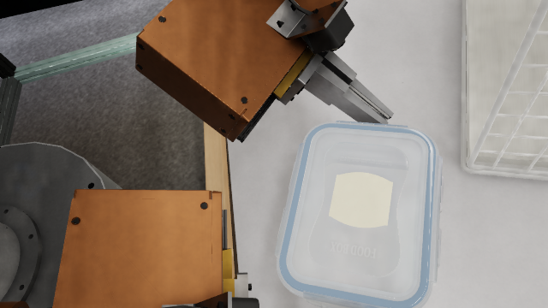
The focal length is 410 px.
<question>How far off is the spot at pixel (68, 40) from the spot at pixel (122, 108) (mm)? Answer in a sentence.</question>
<answer>The vector from the spot at pixel (122, 108) to the spot at pixel (68, 40) has a length of 454 mm.</answer>
<question>Tell me how far into the scene the spot at pixel (545, 1) sits, measured from the camera. In mm, please. Answer in a sentence.</question>
<answer>The camera sees the spot at pixel (545, 1) at a depth of 192 mm.</answer>
<question>Quick one: depth of the spot at pixel (68, 40) (mm)? Answer in a sentence.</question>
<answer>From where the picture was taken, the spot at pixel (68, 40) is about 1518 mm away.</answer>
<question>In terms of distance from the camera, does the spot at pixel (122, 108) exceed the spot at pixel (88, 282)?</question>
<answer>yes</answer>
<question>From this vantage point, how far off is the spot at pixel (148, 172) (mm)? Answer in a sentence.</question>
<answer>The spot at pixel (148, 172) sits 1147 mm from the camera.</answer>
